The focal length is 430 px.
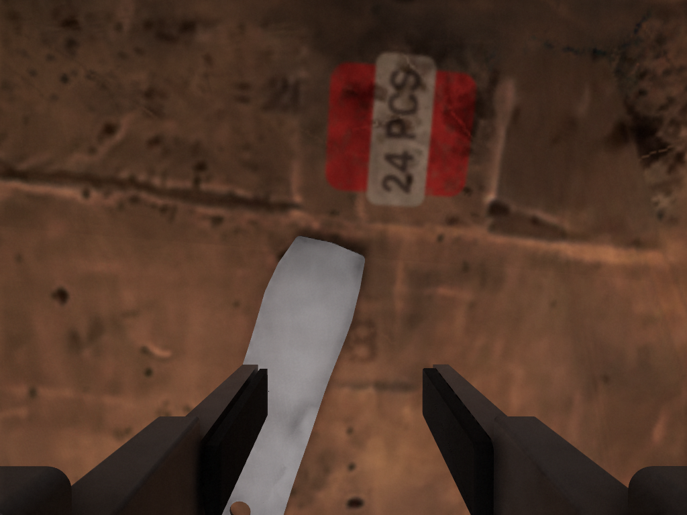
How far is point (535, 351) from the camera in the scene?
157 mm

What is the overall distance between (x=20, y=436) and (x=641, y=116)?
0.251 metres

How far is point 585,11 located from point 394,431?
0.508 ft

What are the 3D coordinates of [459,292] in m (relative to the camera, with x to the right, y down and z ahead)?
(0.041, 0.012, 0.153)

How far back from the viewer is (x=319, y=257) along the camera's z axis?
0.145 meters

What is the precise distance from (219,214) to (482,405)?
0.327ft

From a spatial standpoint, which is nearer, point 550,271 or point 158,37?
point 158,37

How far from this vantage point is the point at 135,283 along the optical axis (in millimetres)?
148

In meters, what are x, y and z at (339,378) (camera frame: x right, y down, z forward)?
(-0.001, 0.043, 0.155)

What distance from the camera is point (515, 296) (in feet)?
0.508

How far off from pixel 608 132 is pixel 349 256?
95mm

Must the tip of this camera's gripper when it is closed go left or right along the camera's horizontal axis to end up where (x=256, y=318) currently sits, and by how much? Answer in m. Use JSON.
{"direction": "left", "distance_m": 0.031}

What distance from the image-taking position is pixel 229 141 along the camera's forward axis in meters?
0.138

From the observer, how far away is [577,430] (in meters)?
0.160

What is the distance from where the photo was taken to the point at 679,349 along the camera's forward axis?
0.511ft

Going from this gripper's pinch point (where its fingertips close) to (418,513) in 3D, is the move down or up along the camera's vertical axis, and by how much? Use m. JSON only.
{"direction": "down", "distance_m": 0.063}

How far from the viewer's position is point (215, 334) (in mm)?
153

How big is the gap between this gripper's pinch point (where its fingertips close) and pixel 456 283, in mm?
61

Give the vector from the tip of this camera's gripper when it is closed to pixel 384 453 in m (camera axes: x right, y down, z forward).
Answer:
(0.015, 0.038, 0.048)

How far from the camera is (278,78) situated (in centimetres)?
13.5

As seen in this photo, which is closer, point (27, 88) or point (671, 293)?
point (27, 88)

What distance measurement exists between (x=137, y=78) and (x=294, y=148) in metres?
0.052

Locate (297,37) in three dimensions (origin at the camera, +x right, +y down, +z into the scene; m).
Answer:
(-0.014, -0.068, 0.134)

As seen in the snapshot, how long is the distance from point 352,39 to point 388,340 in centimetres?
10.0
